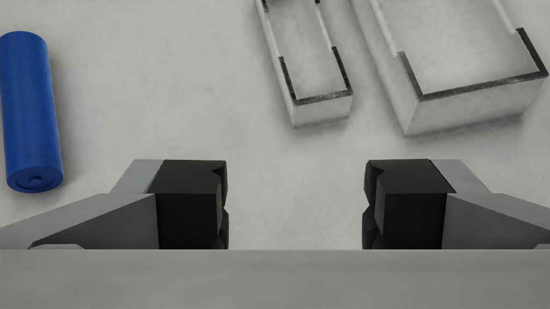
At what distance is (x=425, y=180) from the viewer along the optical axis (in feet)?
0.264

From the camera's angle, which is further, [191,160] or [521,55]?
[521,55]

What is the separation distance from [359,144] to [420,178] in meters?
0.090

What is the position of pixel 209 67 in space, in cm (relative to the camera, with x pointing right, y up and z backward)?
(-2.1, 2.8, -18.5)

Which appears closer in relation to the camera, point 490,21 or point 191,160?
point 191,160

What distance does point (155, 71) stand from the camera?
18.4 cm

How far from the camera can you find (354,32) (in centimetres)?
19.2

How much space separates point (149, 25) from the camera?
19.3cm

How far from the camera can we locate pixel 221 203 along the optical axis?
0.083m

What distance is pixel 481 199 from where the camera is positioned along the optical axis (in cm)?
7.3

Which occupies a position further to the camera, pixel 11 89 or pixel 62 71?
pixel 62 71

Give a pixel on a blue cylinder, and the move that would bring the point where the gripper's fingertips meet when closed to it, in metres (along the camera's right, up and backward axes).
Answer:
[31,153], offset (-0.069, 0.008, -0.056)

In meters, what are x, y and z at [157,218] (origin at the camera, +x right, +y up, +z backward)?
(-0.016, -0.009, -0.077)

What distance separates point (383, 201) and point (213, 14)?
135 mm

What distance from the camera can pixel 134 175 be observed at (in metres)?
0.082

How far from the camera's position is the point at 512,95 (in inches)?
6.42

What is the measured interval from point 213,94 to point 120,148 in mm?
33

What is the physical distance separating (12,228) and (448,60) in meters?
0.153
